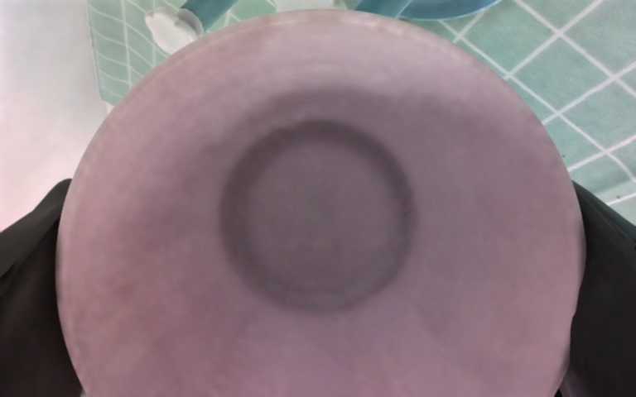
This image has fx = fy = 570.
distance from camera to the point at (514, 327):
96 mm
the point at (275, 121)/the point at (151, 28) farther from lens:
The point at (151, 28)
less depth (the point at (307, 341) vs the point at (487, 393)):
The point at (487, 393)
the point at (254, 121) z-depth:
135 mm
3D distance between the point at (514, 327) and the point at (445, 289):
32 mm
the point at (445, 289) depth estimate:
128 mm
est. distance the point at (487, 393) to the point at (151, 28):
236 mm
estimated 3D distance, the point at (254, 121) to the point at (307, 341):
57 mm
